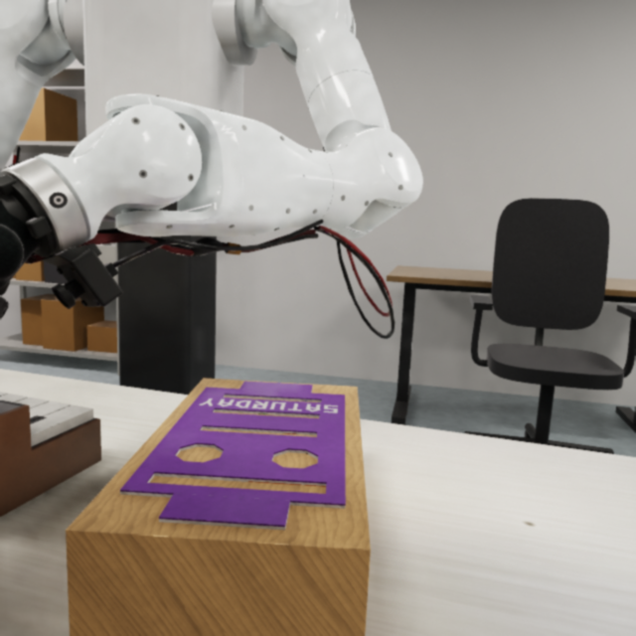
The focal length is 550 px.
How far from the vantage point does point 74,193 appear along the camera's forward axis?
15.18 inches

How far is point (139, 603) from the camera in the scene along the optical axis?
274 mm

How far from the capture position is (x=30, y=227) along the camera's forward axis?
0.368 metres

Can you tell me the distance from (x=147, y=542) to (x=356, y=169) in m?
0.443

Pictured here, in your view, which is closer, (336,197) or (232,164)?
(232,164)

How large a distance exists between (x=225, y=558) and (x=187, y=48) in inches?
27.26

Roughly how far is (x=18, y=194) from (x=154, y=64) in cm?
47.5

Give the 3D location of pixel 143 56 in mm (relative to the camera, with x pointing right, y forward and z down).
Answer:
(-240, 763, -360)

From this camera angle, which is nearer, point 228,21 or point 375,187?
point 375,187

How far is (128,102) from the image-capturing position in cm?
42.9

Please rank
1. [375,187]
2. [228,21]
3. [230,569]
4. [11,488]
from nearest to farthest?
[230,569], [11,488], [375,187], [228,21]

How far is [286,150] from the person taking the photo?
520 millimetres

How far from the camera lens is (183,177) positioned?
0.423 m

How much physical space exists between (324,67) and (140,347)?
48.5 centimetres

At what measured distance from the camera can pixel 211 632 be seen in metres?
0.275

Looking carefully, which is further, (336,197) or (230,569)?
(336,197)

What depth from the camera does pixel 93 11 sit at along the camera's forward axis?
768 millimetres

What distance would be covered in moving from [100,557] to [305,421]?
182 millimetres

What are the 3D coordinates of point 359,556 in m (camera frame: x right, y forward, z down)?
(0.020, 0.265, 0.114)

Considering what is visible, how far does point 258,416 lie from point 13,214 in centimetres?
22.2

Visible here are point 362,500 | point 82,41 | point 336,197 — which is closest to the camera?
point 362,500

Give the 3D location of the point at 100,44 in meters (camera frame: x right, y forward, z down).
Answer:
(-0.303, 0.774, -0.382)

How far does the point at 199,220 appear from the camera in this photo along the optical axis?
458 mm
